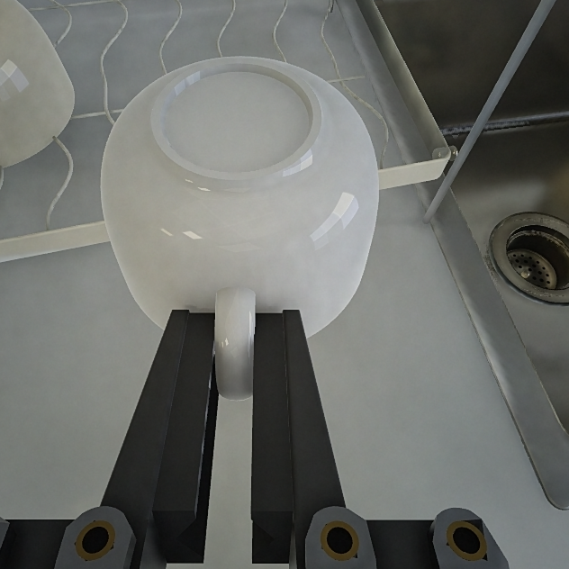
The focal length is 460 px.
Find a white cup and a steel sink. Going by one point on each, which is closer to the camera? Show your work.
White cup: pixel (266, 171), depth ≈ 11.1 cm
Steel sink: pixel (559, 465), depth ≈ 22.9 cm
Comparison: 11.1 < 22.9
Closer to the camera: white cup
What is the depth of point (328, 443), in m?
0.092
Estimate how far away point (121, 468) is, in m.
0.087
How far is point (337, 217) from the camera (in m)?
0.117
